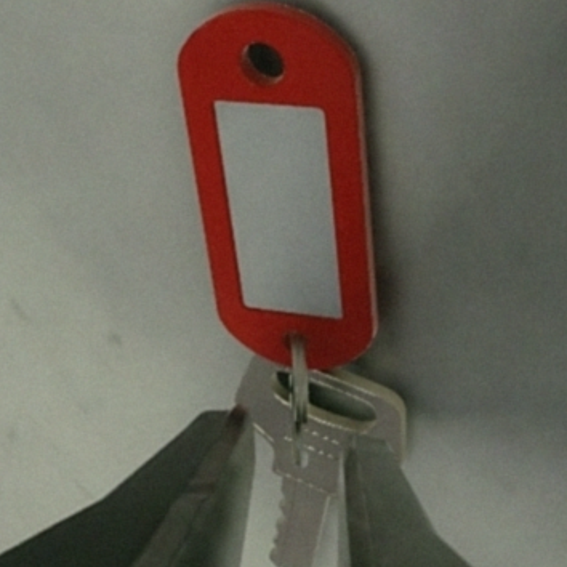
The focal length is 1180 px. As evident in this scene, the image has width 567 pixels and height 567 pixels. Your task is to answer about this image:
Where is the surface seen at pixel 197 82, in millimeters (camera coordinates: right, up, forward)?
(-10, 23, 135)

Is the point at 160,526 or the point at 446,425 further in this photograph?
the point at 446,425

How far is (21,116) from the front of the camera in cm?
16.5

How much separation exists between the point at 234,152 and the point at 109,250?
0.039 metres

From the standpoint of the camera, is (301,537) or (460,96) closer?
(460,96)

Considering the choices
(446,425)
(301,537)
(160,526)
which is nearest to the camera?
(160,526)

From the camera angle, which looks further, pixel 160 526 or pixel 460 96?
pixel 460 96

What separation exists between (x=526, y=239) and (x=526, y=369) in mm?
19

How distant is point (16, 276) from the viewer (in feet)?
0.617

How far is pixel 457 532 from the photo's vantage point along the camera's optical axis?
0.166 metres

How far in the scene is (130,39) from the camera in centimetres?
14.6

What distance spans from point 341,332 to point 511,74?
0.043m

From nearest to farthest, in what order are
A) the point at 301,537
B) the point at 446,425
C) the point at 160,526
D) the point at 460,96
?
the point at 160,526
the point at 460,96
the point at 446,425
the point at 301,537

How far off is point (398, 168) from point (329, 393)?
0.041m

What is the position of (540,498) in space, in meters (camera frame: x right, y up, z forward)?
(0.034, -0.028, 0.153)

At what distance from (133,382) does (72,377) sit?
0.046 feet

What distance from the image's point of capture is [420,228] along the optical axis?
0.139 metres

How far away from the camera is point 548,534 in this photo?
0.156 metres

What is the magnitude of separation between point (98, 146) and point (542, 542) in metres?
0.080

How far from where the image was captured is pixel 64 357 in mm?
194

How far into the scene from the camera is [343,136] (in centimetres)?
13.2

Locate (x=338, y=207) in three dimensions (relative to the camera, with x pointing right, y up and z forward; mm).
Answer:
(6, 9, 138)

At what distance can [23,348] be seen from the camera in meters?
0.199
